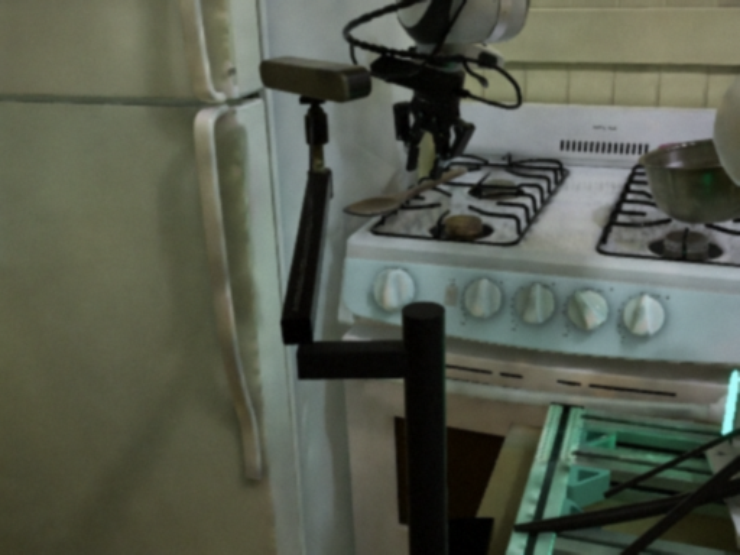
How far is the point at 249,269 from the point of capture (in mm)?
1075

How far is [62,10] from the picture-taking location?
3.400 feet

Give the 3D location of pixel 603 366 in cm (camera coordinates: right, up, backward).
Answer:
(31.8, -12.1, -116.1)

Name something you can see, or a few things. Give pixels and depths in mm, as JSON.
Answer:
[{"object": "stove grate", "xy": [518, 226], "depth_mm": 1244}, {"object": "knob", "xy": [531, 307], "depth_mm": 1131}, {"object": "wooden spoon", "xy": [386, 203], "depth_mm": 1304}]

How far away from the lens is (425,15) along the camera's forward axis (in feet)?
3.543

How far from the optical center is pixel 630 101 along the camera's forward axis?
5.294 ft

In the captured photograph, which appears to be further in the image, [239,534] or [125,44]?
[239,534]

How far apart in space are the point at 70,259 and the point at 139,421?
25.3 centimetres

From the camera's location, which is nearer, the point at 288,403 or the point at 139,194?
the point at 139,194

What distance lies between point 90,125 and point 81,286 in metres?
0.234

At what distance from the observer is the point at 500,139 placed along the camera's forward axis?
1.655 m

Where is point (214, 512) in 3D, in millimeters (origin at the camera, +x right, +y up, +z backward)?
(-227, -343, -1246)

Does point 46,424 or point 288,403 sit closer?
point 288,403

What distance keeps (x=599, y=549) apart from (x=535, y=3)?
1.153 metres

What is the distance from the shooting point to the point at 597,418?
942mm

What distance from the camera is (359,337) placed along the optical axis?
4.202 feet

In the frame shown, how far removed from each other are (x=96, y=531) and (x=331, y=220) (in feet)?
2.026

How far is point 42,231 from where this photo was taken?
117.2cm
